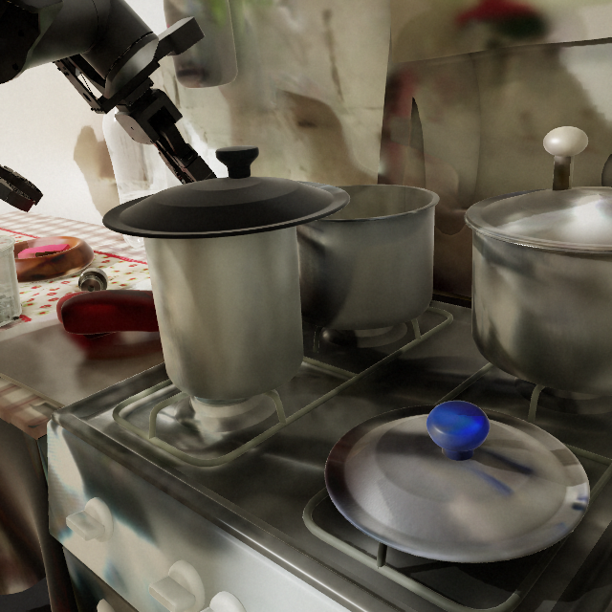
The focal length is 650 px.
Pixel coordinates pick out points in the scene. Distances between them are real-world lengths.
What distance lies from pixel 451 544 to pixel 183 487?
0.708 feet

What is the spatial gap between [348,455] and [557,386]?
0.199 m

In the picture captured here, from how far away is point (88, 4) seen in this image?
64.2 cm

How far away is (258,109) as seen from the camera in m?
1.113

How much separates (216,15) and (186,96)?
0.224 meters

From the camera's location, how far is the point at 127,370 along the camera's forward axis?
781mm

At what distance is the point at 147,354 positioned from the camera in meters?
0.821

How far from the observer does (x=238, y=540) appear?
1.488 ft

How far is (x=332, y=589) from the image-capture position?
15.67 inches

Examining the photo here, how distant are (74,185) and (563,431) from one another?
4.424 ft

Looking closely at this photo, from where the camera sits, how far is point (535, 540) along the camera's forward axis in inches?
15.11

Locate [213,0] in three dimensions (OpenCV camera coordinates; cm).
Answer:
(-14.2, -47.1, 100.1)

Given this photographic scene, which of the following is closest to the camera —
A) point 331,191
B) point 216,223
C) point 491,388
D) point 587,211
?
point 216,223

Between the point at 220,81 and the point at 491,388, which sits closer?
the point at 491,388

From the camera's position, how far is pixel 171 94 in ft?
4.049

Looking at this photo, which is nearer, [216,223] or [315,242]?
[216,223]

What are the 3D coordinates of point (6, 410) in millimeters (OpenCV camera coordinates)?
(-333, 116, 722)
